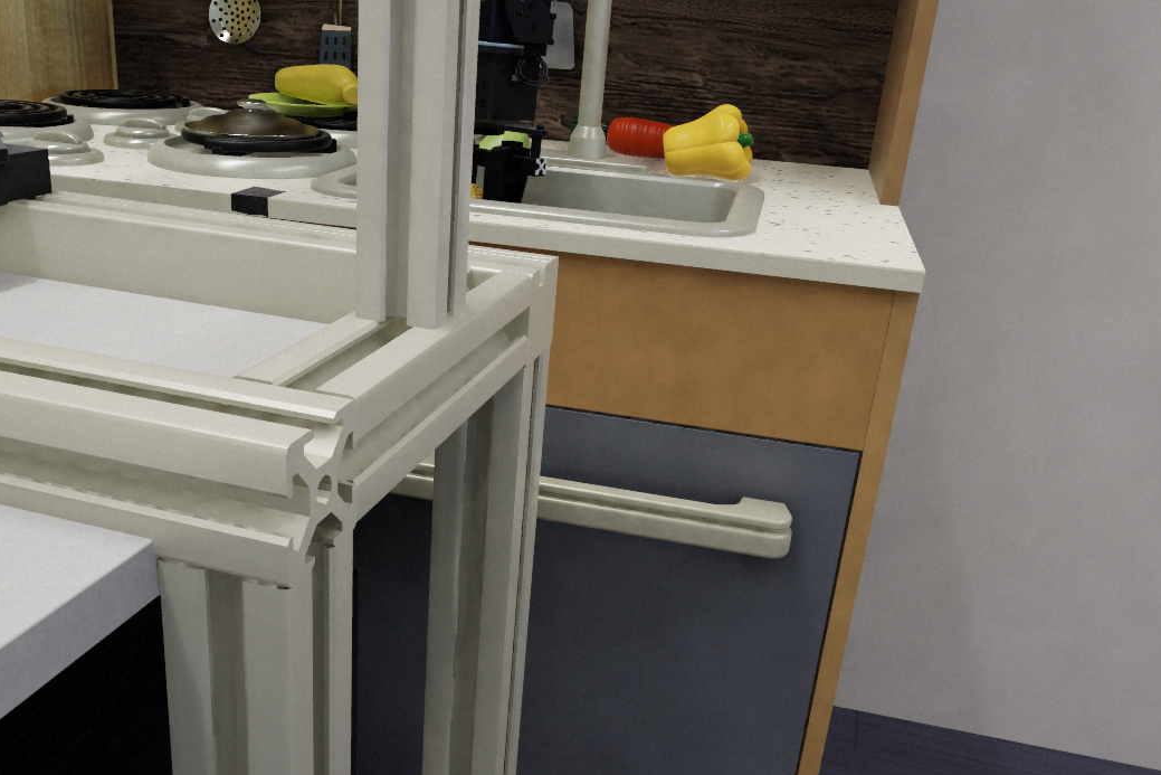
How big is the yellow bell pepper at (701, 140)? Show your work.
True size ≈ 6.4 cm
Edges: (662, 138), (753, 144)
Size in the image = √((753 − 662)² + (144 − 138)²) = 91 px
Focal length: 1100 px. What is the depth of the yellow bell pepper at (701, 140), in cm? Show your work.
Depth = focal length × true size ÷ size in the image = 1100 × 6.4 ÷ 91 = 77.4 cm
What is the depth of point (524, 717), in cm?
71.9
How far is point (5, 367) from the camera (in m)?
0.325
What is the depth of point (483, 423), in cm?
48.9
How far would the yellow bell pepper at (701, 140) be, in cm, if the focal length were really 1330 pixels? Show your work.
Depth = focal length × true size ÷ size in the image = 1330 × 6.4 ÷ 91 = 93.5 cm
